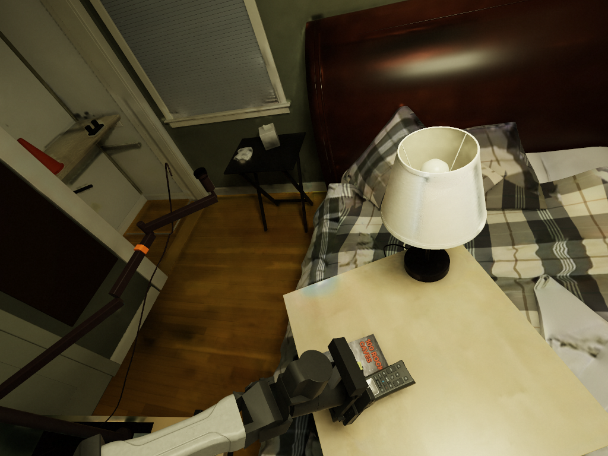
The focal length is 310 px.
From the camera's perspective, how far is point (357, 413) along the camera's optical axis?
0.563m

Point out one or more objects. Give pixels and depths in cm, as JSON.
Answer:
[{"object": "folding tray table", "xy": [278, 156], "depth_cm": 215.7}, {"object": "black remote control", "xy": [382, 383], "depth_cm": 65.2}, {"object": "table lamp", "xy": [426, 222], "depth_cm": 62.2}]

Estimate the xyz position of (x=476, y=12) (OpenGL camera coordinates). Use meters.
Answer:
(0.795, 0.992, -1.444)

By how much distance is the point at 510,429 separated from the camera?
615 mm

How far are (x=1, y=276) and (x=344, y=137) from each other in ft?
6.265

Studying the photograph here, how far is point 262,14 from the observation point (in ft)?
5.883

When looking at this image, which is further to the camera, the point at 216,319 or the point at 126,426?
the point at 216,319

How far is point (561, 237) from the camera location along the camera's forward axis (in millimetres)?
1279

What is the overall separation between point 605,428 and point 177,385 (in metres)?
2.041

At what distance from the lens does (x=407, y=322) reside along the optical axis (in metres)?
0.803

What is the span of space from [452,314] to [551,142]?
1.353 meters

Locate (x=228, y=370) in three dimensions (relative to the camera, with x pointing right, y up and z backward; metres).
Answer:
(-0.467, -0.889, -1.949)

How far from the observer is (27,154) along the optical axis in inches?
64.62

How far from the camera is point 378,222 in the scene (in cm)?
158.2

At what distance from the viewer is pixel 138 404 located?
1958mm

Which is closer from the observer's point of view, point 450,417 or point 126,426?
point 450,417

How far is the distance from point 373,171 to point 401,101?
0.409m

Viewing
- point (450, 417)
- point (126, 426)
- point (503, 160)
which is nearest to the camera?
point (450, 417)
